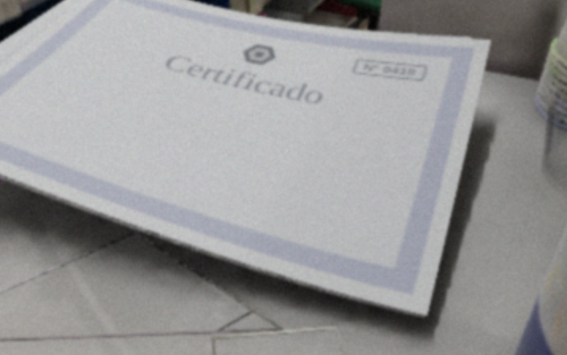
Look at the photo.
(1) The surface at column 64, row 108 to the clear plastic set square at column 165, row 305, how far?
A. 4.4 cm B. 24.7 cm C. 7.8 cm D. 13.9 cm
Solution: D.
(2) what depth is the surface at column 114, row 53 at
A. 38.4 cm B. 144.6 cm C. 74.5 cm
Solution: A.
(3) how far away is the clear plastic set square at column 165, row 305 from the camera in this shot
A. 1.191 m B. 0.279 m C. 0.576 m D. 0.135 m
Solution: B.
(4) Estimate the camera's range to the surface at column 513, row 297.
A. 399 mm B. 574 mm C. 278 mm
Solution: C.
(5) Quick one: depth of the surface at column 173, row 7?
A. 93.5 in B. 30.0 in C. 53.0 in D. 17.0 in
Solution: D.
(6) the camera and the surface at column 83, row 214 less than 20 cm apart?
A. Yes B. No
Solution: B.
